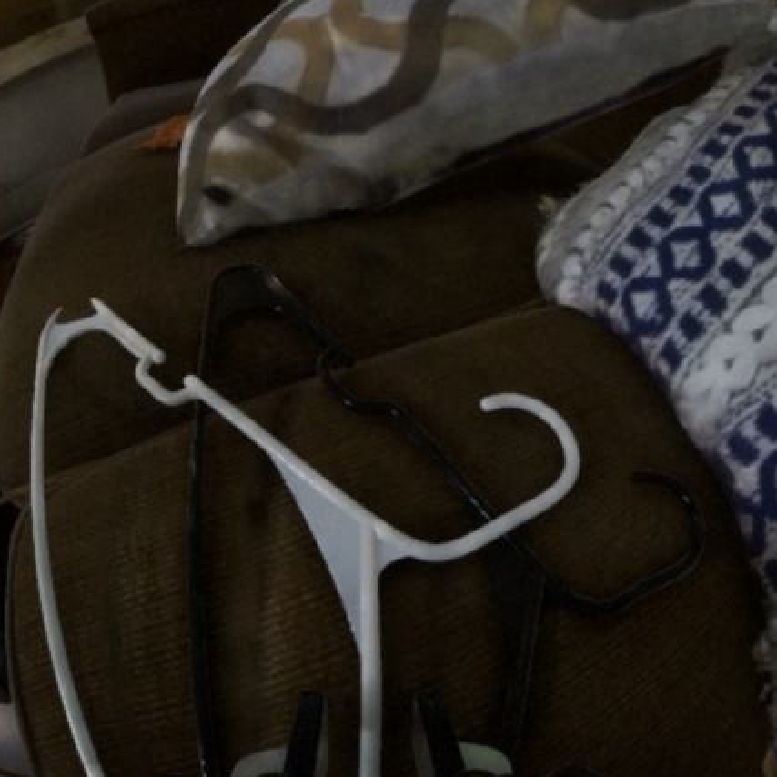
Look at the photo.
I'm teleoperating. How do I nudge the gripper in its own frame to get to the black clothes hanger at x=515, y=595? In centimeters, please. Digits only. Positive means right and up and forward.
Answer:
(5.5, 2.4, 3.6)
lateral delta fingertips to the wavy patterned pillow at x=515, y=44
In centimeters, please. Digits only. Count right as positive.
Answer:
8.7
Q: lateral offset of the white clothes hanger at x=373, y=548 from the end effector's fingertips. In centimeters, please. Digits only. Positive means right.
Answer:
0.2
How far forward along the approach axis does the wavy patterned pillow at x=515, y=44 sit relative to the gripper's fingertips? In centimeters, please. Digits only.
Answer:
5.3
